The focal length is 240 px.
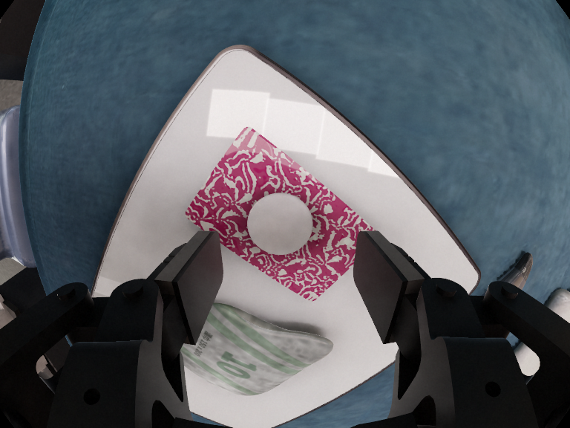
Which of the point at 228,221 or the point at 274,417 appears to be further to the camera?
the point at 274,417

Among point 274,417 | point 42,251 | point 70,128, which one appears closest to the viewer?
point 70,128

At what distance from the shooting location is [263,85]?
9.8cm

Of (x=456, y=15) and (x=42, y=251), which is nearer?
(x=456, y=15)

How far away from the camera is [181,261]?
0.060 metres

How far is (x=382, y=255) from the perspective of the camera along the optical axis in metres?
0.064

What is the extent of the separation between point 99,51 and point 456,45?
216mm

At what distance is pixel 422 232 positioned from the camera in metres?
0.120

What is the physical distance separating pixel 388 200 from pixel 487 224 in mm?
89

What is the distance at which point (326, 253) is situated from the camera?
120 mm

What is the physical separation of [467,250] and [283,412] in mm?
220

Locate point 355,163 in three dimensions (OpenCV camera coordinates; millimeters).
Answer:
(34, -24, 109)

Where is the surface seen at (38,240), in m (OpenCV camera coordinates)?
(-0.219, 0.023, 0.128)

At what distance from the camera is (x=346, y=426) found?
202 mm

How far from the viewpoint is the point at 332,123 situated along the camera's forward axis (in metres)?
0.104

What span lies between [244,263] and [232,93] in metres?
0.087

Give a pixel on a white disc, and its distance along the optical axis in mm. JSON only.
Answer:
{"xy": [277, 225], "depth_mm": 102}

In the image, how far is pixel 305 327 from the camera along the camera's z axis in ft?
0.457
